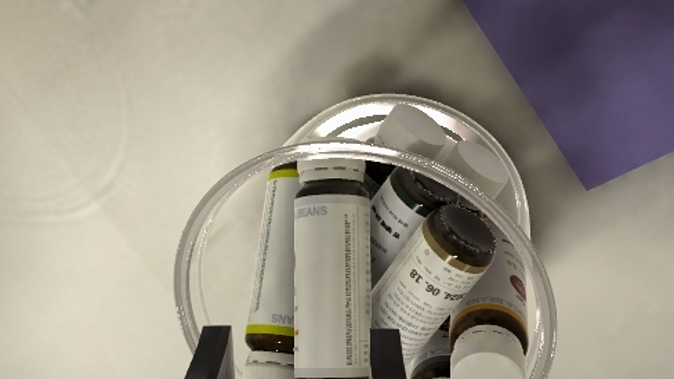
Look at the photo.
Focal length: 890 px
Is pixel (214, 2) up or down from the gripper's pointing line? For pointing at pixel (214, 2), the required vertical shift in gripper coordinates is up.
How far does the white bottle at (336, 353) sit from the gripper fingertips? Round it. 5 cm in a straight line.
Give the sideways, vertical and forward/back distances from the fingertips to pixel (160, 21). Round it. The fingertips need to go 6 cm to the left, 7 cm up and 13 cm forward.
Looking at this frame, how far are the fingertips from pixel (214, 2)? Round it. 15 cm, roughly.
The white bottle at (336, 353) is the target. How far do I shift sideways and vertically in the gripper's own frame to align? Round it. To line the gripper up with the white bottle at (336, 353) in its own frame, it should move 1 cm to the right and 2 cm down.
